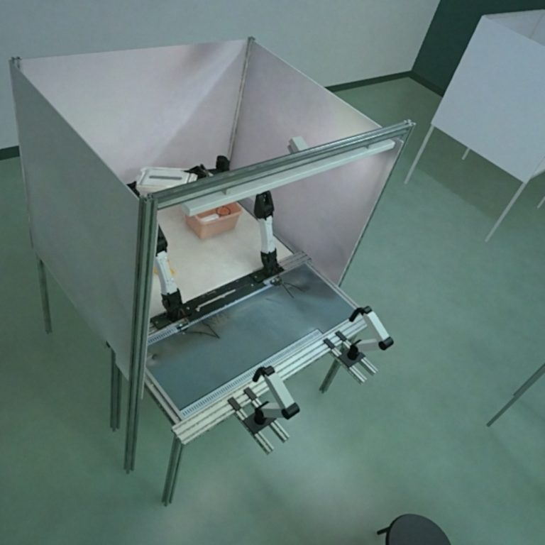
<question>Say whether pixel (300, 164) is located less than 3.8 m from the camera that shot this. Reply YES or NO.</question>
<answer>YES.</answer>
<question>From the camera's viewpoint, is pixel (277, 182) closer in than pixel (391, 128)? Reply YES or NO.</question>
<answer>YES.</answer>
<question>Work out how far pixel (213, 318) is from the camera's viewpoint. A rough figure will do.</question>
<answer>Around 2.5 m.</answer>
